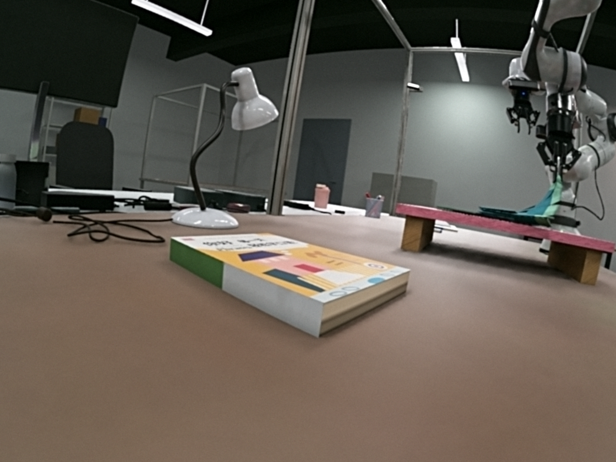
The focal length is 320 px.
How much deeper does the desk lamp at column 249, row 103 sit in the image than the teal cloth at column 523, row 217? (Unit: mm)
115
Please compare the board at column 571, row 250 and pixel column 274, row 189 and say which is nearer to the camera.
board at column 571, row 250
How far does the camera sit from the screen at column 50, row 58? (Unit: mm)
576
